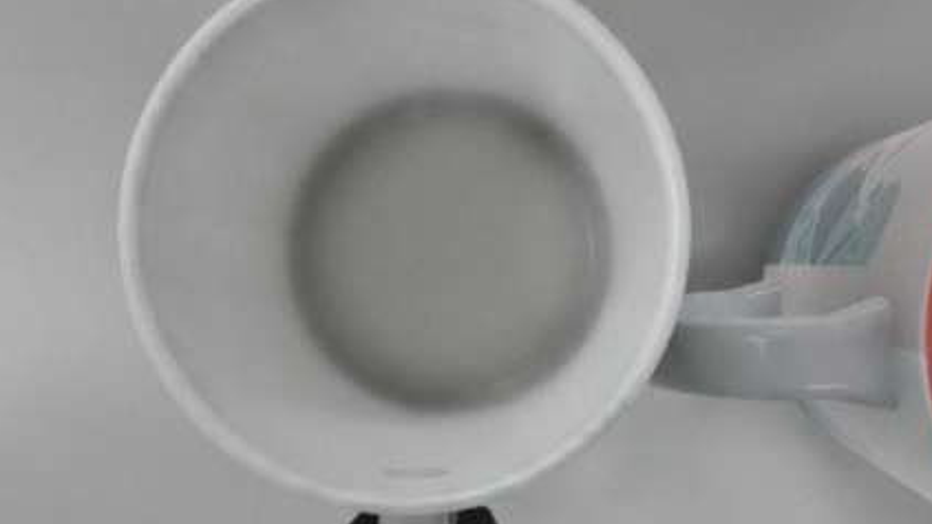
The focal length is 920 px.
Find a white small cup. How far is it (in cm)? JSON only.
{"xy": [405, 226], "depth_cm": 14.9}
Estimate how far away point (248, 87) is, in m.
0.109
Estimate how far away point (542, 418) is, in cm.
12.0
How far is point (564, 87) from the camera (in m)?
0.121
